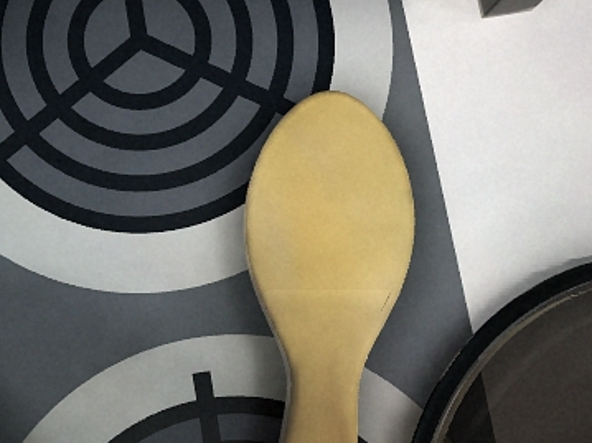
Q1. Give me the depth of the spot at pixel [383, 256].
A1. About 19.6 cm from the camera.

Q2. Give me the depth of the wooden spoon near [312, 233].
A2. About 19.6 cm from the camera.

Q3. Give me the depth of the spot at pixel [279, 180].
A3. About 19.8 cm from the camera.

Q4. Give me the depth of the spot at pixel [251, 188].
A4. About 19.7 cm from the camera.

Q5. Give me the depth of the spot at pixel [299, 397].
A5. About 18.8 cm from the camera.

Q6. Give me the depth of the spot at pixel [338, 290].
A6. About 19.3 cm from the camera.

